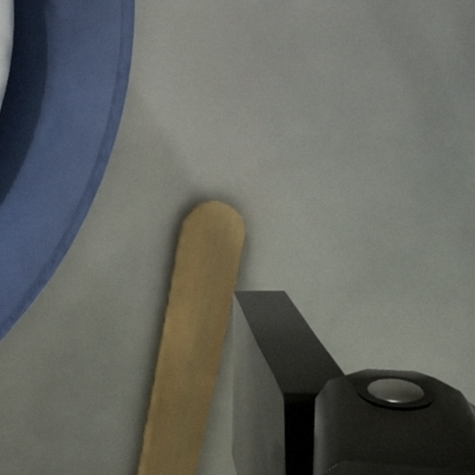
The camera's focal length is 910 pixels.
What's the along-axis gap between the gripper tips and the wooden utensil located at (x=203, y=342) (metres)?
0.118
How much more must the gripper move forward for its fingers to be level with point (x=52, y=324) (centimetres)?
11.4
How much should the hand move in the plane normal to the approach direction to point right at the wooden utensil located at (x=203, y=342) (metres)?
0.024 right and 0.032 down
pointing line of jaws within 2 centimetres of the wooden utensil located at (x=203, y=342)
No
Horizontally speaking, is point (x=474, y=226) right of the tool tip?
Yes
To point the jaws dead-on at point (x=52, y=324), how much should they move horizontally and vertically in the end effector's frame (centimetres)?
1.6 left and 2.6 down
